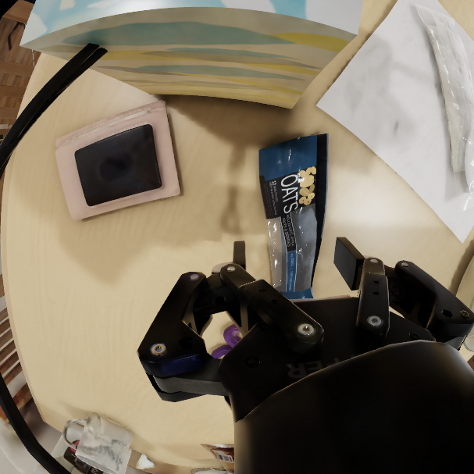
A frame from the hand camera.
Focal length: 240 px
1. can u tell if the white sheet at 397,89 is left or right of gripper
Right, judging by the image.
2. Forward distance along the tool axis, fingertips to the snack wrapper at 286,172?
About 1.0 cm.
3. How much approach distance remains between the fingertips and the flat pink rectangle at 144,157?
About 2.0 cm, forward only.
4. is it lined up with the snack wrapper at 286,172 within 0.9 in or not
no
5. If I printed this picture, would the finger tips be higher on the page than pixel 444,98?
No.
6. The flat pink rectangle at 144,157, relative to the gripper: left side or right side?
From what I can see, left.
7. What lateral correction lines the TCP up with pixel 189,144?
For pixel 189,144: 7.3 cm to the left.
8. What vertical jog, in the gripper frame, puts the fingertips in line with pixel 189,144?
Go 7.5 cm up.
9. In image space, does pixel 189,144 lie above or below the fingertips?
In the photo, pixel 189,144 is above the fingertips.
